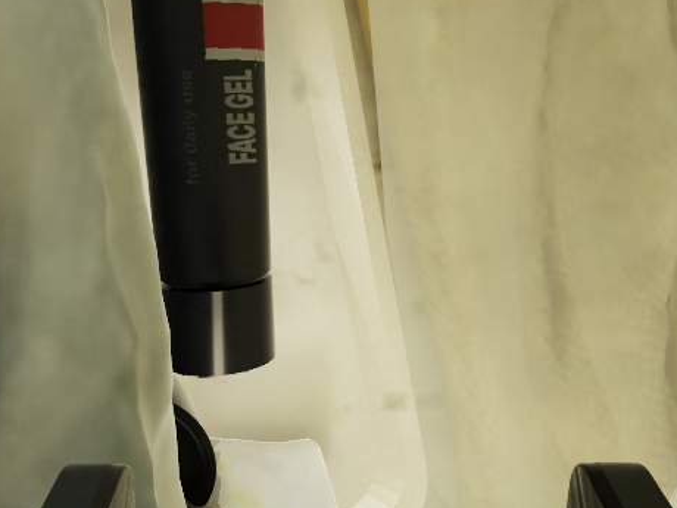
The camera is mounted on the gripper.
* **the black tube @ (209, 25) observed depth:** 6.9 in
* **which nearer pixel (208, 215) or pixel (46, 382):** pixel (46, 382)
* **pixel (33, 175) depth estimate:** 4.2 in
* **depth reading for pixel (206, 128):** 7.0 in
